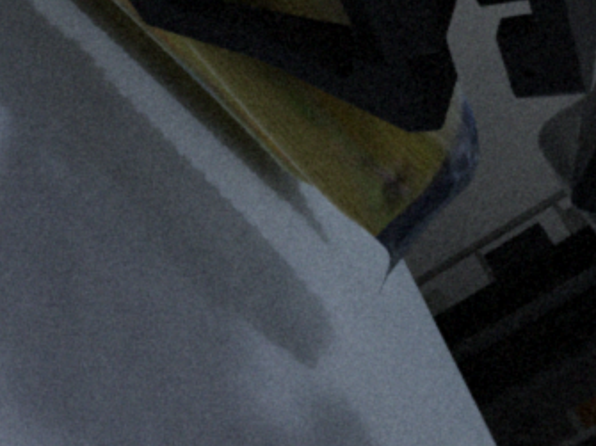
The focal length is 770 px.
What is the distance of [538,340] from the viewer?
662 millimetres

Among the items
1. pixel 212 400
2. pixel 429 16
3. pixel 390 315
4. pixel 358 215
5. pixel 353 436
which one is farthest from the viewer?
pixel 390 315

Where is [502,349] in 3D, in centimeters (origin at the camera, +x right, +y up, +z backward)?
(18.0, -11.1, -69.1)

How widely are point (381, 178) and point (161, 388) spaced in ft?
0.292

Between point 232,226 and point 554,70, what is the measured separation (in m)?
0.145

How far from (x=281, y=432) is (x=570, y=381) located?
541 mm

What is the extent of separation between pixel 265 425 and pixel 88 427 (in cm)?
7.0

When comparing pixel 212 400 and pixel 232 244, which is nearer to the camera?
pixel 212 400

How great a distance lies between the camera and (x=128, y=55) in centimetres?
27.5

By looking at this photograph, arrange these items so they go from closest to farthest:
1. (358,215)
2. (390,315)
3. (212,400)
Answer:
(212,400) → (358,215) → (390,315)

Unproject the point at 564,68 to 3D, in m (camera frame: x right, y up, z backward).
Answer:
(0.049, 0.028, -0.141)

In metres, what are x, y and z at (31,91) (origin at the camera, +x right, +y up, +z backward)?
(-0.068, 0.033, -0.194)

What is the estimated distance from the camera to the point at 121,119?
23.5 cm

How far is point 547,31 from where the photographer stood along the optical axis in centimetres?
13.6

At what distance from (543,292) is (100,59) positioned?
21.29 inches

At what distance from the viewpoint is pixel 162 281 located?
0.649ft

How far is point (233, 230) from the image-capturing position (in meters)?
0.266

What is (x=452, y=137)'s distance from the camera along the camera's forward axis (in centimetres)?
24.1

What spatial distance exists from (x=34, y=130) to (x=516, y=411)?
1.991 feet

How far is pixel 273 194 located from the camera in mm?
334

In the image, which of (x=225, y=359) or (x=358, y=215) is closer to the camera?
(x=225, y=359)

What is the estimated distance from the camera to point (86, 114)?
0.706 ft

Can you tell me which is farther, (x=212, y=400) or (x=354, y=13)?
(x=212, y=400)
